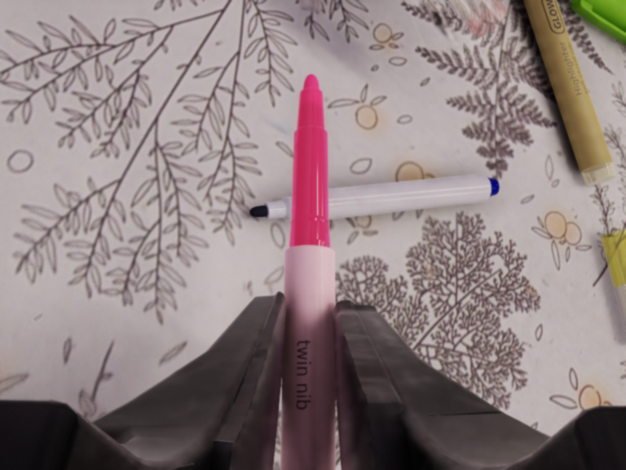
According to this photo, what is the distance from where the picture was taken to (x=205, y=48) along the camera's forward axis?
0.730ft

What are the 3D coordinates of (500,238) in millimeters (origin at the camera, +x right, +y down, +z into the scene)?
(64, 1, 248)

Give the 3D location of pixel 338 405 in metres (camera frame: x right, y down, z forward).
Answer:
(0.005, 0.032, 0.139)

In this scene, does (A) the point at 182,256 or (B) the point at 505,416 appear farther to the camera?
(A) the point at 182,256

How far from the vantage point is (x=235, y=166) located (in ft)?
0.71

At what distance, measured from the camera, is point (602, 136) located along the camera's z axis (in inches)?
10.44

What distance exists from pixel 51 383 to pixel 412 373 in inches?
4.39

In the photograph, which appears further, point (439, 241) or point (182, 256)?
point (439, 241)

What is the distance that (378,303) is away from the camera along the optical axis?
22.2cm

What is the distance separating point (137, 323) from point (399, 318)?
3.14 inches

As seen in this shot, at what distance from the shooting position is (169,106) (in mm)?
212

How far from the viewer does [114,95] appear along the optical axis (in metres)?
0.21

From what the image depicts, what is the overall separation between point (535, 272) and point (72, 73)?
0.532 ft

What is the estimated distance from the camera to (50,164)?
0.637 ft

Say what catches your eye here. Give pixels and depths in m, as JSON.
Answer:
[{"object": "white pen", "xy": [421, 192], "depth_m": 0.228}, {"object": "yellow pen", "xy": [597, 172], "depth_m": 0.262}]

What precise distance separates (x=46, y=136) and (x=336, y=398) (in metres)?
0.11

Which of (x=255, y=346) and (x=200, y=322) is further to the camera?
(x=200, y=322)

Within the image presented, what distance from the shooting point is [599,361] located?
0.25 meters
